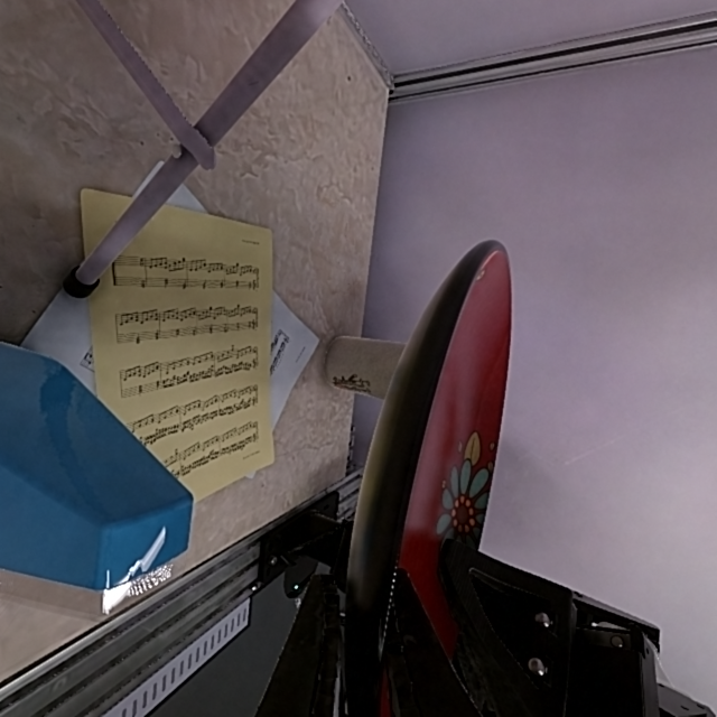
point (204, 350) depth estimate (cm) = 40.7
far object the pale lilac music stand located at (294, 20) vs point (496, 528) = point (496, 528)
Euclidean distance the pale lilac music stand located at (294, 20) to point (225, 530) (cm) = 48.8
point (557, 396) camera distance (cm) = 65.1
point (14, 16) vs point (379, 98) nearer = point (14, 16)
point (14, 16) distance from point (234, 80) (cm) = 19.0
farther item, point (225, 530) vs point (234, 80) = point (225, 530)
